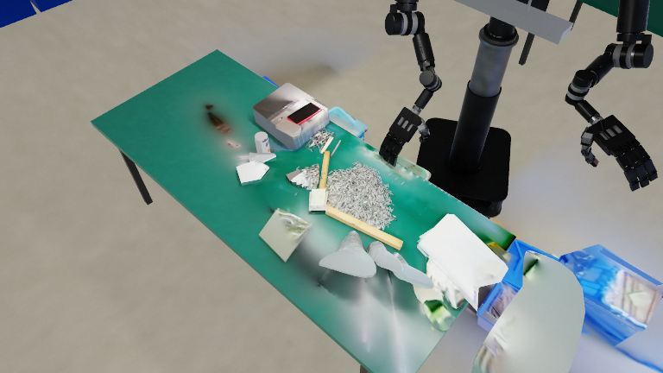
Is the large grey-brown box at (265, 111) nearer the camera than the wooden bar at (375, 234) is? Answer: Nope
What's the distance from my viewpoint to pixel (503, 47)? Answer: Approximately 7.3 feet
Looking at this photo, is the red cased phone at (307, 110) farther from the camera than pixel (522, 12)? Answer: Yep
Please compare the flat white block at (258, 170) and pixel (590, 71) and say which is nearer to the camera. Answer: Pixel (590, 71)
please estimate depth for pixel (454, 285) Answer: Approximately 6.6 feet
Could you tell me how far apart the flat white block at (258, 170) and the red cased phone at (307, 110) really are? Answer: Approximately 1.4 feet
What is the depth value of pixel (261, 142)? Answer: Approximately 8.0 feet
